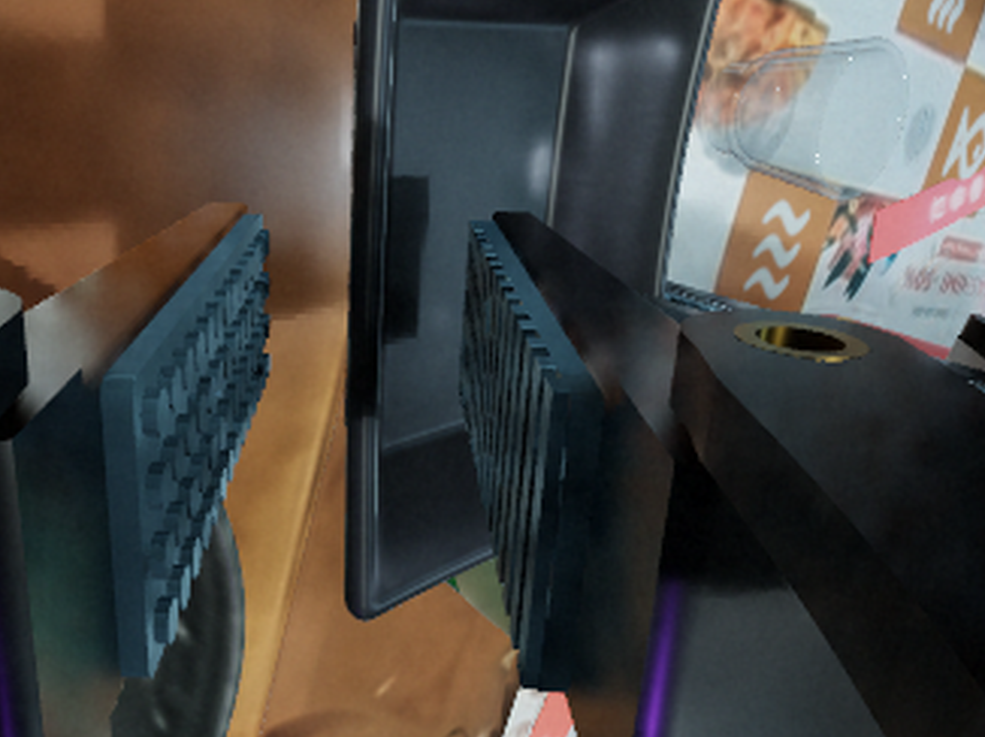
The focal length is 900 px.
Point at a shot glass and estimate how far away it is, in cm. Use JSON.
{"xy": [802, 131], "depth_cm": 29.7}
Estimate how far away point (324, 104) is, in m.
0.248
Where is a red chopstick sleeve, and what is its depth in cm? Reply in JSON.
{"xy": [904, 231], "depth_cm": 44.9}
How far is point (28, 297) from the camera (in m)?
0.212
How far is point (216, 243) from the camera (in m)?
0.091
